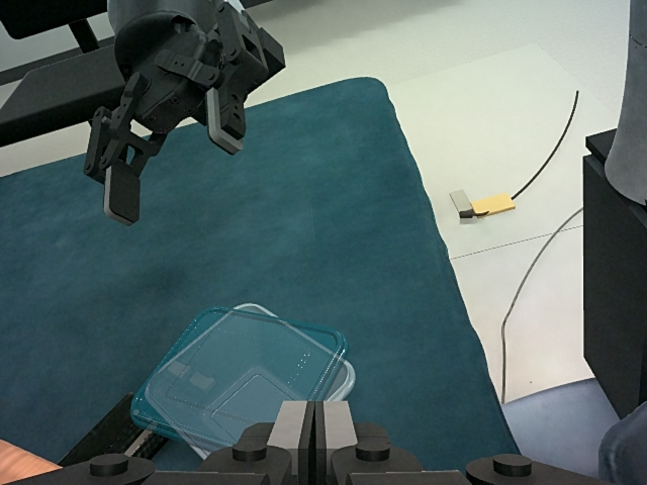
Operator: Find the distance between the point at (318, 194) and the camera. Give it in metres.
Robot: It's about 0.714 m away.
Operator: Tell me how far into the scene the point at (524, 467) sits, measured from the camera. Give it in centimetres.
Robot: About 7.8 cm from the camera.
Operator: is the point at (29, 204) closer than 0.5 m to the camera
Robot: Nope
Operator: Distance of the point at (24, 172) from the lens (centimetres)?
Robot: About 99.6 cm.
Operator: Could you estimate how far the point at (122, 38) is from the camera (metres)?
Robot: 0.408 m or so.
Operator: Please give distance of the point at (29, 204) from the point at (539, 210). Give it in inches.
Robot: About 48.5 in, straight-line.
